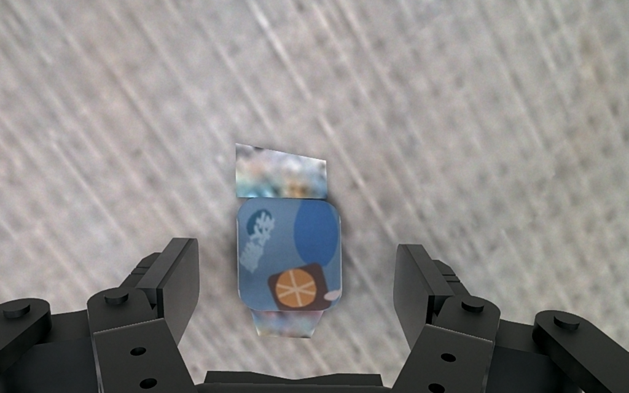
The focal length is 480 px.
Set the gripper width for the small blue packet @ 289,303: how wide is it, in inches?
Around 1.4 inches, I'd say.

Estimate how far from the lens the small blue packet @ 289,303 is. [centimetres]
Roughly 16.7 centimetres.

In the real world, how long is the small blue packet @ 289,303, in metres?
It measures roughly 0.068 metres.

